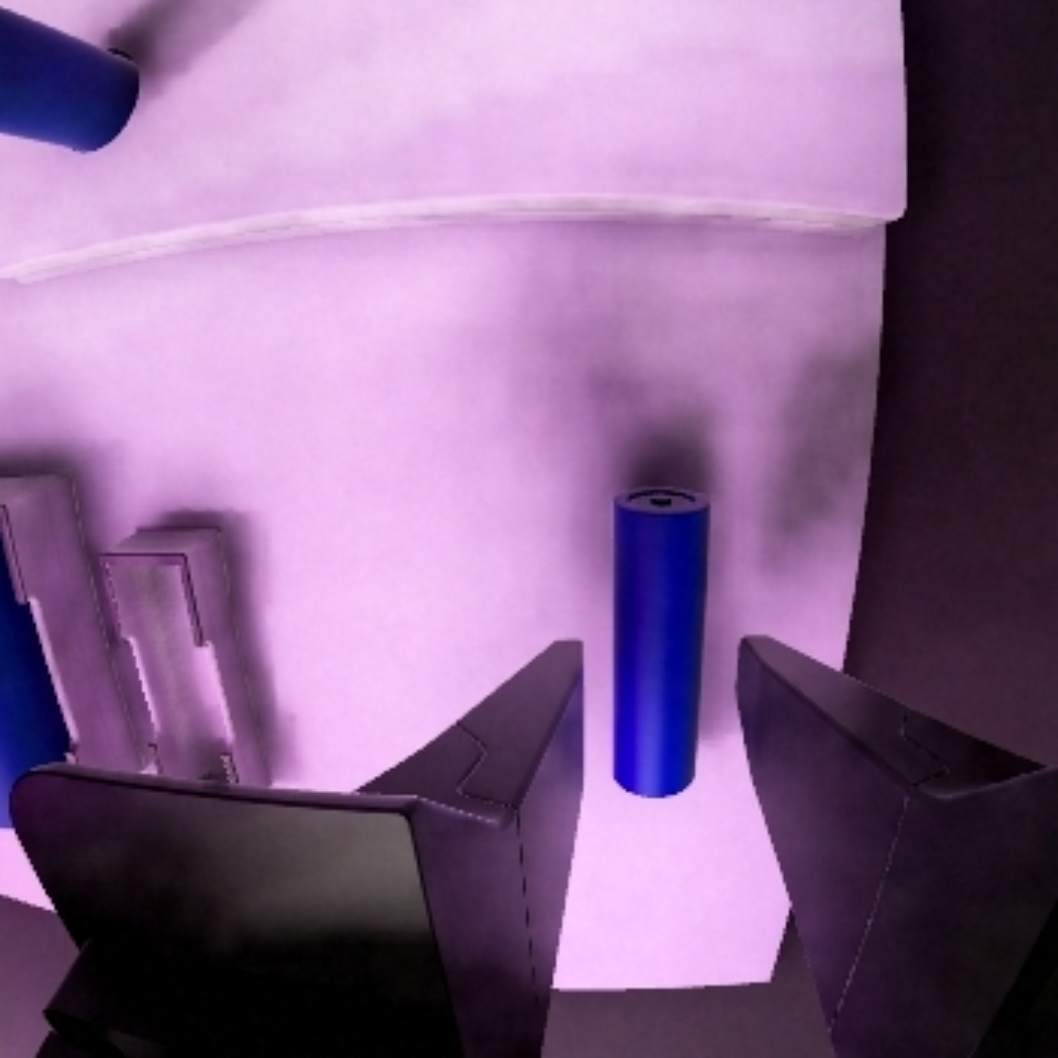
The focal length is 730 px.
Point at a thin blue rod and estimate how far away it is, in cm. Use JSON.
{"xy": [666, 742], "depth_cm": 11.2}
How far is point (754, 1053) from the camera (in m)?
0.176
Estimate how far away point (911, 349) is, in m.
0.111
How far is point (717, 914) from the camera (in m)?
0.145
